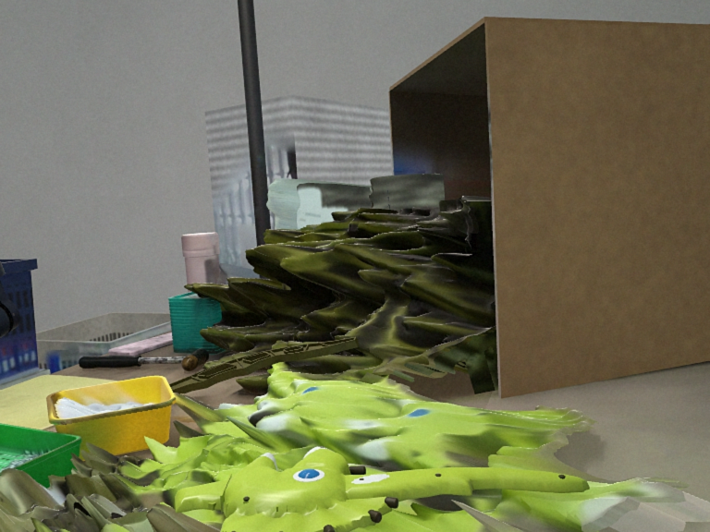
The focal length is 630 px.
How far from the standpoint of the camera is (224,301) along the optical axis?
1039mm

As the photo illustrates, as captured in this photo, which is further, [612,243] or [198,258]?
[198,258]

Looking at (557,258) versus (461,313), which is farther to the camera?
(461,313)

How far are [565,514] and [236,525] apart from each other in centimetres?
20.6

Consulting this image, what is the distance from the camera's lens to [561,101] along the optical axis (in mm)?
726

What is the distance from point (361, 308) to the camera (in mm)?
910

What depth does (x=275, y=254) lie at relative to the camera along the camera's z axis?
0.877 metres

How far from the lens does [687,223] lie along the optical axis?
801mm

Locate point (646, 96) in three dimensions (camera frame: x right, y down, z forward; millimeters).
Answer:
(356, -207, 764)

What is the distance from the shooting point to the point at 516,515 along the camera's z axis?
410mm

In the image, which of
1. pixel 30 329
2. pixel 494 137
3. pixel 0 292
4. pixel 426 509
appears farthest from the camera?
pixel 30 329

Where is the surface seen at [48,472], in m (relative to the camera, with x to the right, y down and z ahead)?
(-0.276, 0.186, 0.563)

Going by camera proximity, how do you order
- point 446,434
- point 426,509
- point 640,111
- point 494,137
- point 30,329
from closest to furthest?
point 426,509, point 446,434, point 494,137, point 640,111, point 30,329

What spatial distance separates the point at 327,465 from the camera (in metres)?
0.436

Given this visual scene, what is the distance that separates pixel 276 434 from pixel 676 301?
0.551m

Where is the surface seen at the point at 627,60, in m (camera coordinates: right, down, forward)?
(0.327, -0.247, 0.750)

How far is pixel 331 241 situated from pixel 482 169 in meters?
0.448

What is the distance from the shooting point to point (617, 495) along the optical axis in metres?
0.404

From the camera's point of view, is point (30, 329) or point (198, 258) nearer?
point (198, 258)

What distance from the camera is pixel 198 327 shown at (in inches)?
41.09

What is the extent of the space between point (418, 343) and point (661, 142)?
0.392 metres

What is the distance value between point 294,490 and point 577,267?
1.615 feet

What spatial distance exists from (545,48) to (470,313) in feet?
1.081
